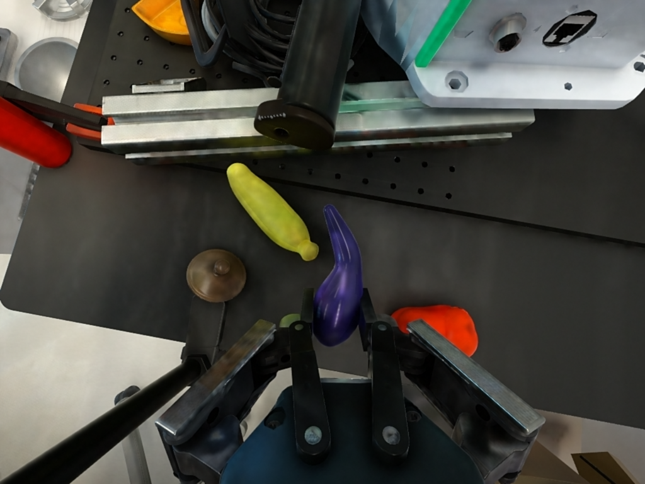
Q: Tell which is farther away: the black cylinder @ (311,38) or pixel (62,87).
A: Pixel (62,87)
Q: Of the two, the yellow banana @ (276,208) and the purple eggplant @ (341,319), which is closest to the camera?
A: The purple eggplant
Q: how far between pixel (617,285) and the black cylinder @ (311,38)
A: 0.334m
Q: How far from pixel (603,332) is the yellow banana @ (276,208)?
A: 0.312m
